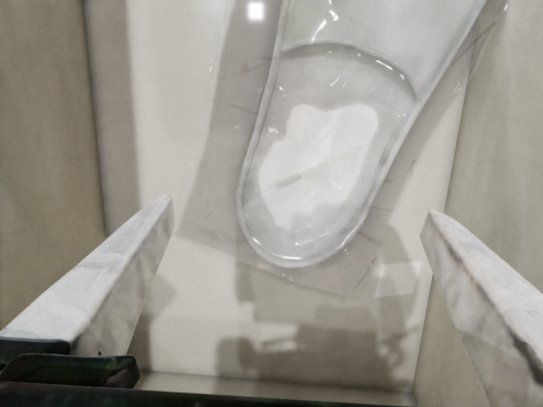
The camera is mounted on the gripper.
[request] Check if pixel (514, 274) is closer to camera than pixel (96, 79).
(A) Yes
(B) No
[reply] A
[request] the depth at pixel (491, 320)?
(A) 0.320 m
(B) 0.083 m
(C) 0.163 m
[reply] B
[request] Which is farther from the spot the photo was taken from, pixel (297, 385) or pixel (37, 130)?
(A) pixel (37, 130)
(B) pixel (297, 385)
[reply] B
[request] Tell me the distance between the camera and pixel (155, 19).
(A) 0.103 m
(B) 0.216 m
[reply] B
[request] Checking: how far is pixel (318, 181) from pixel (514, 274)?
(A) 0.263 m
(B) 0.132 m
(C) 0.522 m
[reply] B
